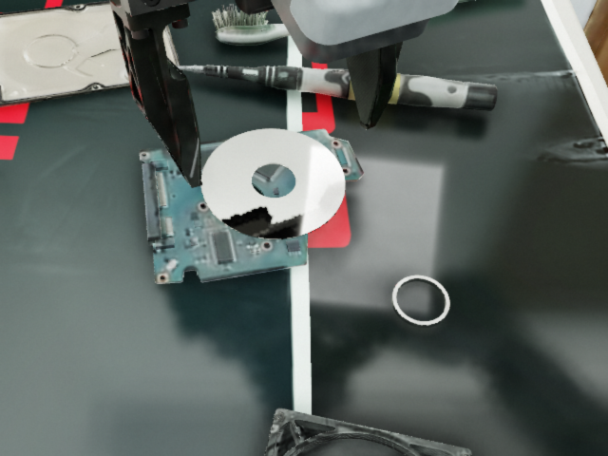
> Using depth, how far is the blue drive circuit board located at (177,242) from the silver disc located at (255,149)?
about 6.2 centimeters
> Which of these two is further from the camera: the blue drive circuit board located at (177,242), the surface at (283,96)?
the surface at (283,96)
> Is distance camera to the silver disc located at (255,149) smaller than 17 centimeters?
no
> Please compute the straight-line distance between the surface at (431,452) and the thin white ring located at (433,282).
about 7.3 centimeters
